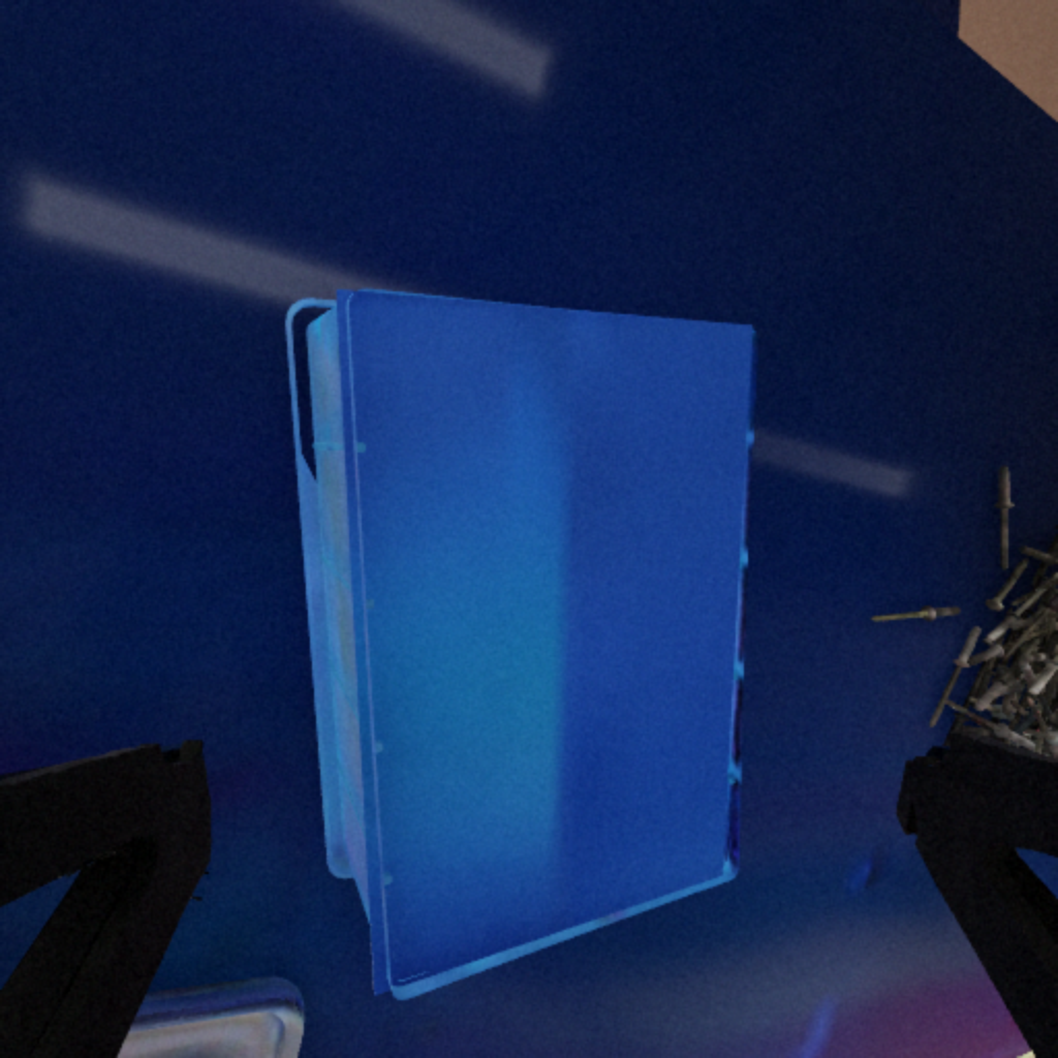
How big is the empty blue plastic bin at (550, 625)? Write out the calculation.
True size ≈ 13.4 cm
Edges: (521, 304), (521, 956)
Size in pixels = 956 - 304 = 652 px
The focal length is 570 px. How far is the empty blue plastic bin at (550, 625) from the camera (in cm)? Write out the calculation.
Depth = focal length * true size / size in pixels = 570 * 13.4 / 652 = 11.7 cm
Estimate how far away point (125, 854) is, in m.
0.060
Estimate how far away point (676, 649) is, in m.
0.125
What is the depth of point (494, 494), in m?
0.105
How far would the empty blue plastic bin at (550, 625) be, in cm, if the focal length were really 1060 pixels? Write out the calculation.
Depth = focal length * true size / size in pixels = 1060 * 13.4 / 652 = 21.8 cm
